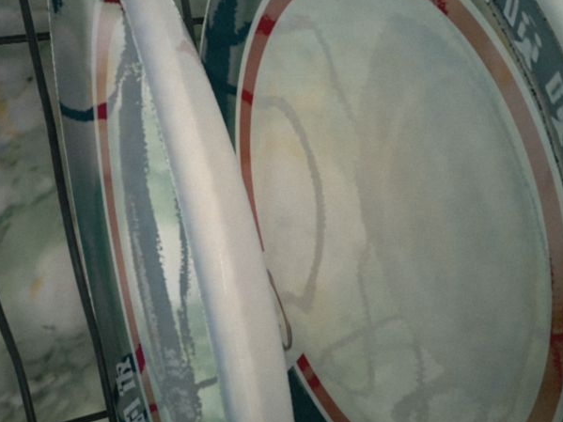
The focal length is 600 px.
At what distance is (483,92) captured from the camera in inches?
4.49

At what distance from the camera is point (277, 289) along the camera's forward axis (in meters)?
0.22

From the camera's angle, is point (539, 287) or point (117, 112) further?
point (117, 112)

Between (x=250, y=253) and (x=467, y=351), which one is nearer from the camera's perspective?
(x=250, y=253)

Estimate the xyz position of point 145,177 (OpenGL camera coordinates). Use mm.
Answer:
(-35, 9, -155)

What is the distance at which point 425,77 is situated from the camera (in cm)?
13.0

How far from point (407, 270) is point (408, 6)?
0.06 meters

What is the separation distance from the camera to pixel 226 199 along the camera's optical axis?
66 mm

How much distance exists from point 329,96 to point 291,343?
0.10m

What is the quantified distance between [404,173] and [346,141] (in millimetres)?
26

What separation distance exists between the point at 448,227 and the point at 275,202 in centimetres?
9.0

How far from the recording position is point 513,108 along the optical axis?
106 mm

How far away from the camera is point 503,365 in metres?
0.12

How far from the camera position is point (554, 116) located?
3.72 inches

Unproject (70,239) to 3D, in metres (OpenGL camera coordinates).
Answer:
(-0.066, -0.009, -0.190)

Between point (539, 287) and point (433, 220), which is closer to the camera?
point (539, 287)

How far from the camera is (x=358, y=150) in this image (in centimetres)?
15.9
